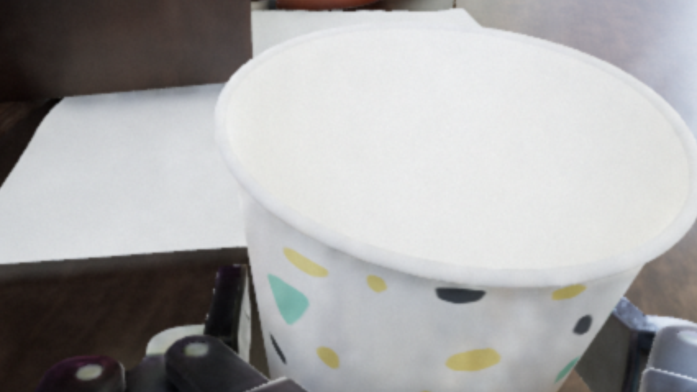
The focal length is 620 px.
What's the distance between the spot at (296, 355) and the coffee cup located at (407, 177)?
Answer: roughly 7.1 cm
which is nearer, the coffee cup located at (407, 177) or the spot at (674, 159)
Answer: the spot at (674, 159)
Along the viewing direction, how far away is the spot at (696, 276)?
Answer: roughly 26.4 cm
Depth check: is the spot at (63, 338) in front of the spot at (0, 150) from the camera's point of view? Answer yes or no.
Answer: yes
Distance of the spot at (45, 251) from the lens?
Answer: roughly 23.9 cm
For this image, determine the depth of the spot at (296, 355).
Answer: roughly 12.1 cm
